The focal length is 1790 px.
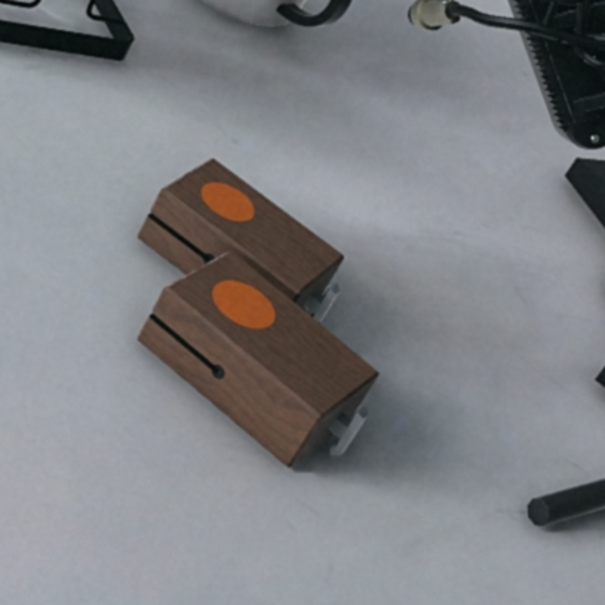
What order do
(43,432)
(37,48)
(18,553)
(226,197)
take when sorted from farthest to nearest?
(37,48)
(226,197)
(43,432)
(18,553)

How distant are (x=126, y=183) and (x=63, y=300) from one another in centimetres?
11.1

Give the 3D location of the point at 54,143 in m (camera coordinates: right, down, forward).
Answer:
(-0.124, -0.080, 0.898)

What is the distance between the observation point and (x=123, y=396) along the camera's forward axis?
2.553 feet

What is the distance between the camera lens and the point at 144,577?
0.703 metres

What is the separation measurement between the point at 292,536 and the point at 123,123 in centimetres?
27.9

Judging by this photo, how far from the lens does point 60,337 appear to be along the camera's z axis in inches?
31.06

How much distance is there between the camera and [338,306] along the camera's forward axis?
2.963ft

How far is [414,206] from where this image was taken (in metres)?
1.011

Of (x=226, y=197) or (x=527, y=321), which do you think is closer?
(x=226, y=197)

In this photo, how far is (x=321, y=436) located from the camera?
0.799 meters

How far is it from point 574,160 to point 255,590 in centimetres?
47.1

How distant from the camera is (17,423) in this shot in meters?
0.736

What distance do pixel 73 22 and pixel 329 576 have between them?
0.387 meters

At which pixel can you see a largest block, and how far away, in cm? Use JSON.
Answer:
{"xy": [206, 322], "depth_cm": 78.6}

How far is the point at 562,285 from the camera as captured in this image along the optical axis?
1020 millimetres

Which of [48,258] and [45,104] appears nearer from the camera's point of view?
[48,258]

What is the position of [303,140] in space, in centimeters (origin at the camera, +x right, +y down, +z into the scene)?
(0.0, -9.2, 101.1)
